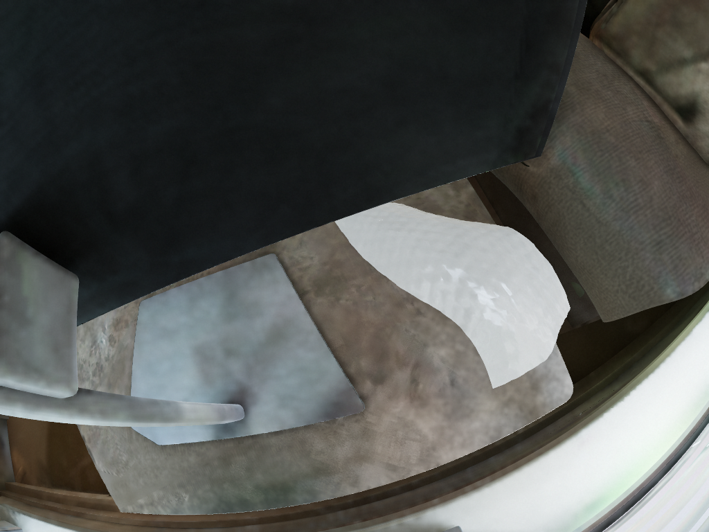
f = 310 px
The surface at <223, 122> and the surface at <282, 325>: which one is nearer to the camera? the surface at <223, 122>
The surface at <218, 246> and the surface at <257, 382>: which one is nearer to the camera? the surface at <218, 246>
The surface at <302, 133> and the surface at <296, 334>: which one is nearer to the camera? the surface at <302, 133>
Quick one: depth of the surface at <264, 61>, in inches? 2.8 inches
